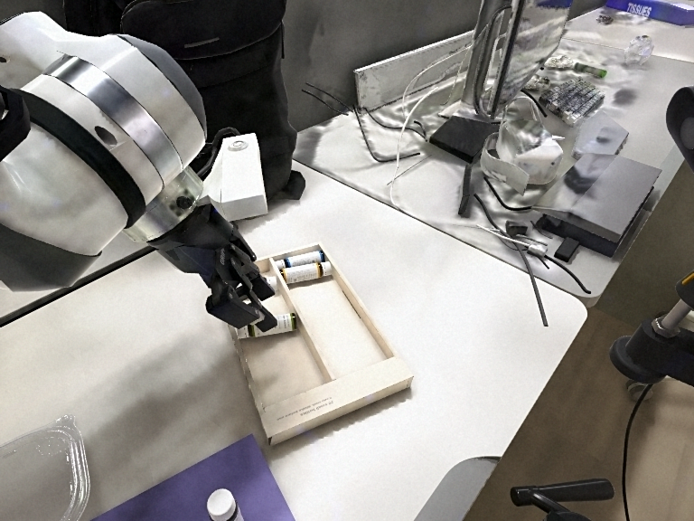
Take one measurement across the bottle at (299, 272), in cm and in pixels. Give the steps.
Actual size ≈ 6.2 cm
Opposite edges: (282, 276), (322, 269)
Size in the image = √((322 − 282)² + (276 − 269)²) = 41 px
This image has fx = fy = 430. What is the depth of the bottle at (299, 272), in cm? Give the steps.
Distance from the camera = focal length × actual size ÷ size in the image = 430 × 6.2 ÷ 41 = 65.0 cm
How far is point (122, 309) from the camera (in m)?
0.611
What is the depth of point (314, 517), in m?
0.414
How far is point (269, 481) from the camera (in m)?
0.436
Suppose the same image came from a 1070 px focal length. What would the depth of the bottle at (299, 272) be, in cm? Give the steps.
Distance from the camera = focal length × actual size ÷ size in the image = 1070 × 6.2 ÷ 41 = 161.8 cm
